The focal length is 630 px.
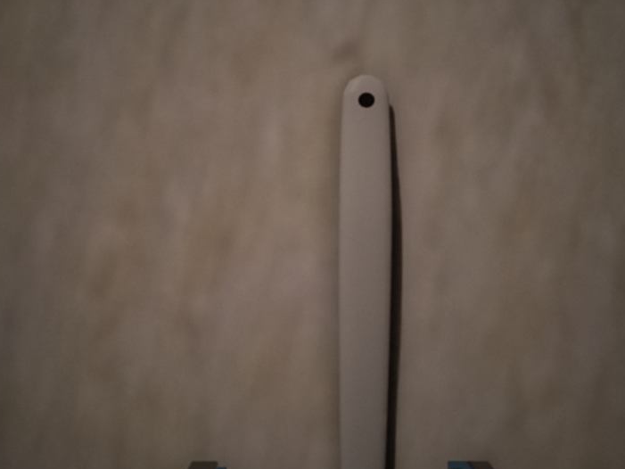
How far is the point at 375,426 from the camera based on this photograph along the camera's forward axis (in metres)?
0.163

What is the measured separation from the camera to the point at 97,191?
16.8 cm

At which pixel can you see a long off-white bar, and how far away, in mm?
[370, 315], 161 mm

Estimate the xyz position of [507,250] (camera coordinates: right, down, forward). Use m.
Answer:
(0.052, 0.004, 0.170)

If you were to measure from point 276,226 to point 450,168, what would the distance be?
0.160ft

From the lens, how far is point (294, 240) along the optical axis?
6.67 inches

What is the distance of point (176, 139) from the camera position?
0.552 feet

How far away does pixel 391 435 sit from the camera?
17.1 centimetres

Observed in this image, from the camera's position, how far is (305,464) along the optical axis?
0.562 ft

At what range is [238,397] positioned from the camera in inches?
6.72

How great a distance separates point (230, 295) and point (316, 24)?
7.6 cm

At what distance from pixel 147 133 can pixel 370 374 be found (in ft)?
0.282

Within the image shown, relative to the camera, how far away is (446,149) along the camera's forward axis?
169 mm

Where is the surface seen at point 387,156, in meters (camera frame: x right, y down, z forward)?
(0.019, -0.020, 0.162)

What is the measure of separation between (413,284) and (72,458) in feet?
0.335
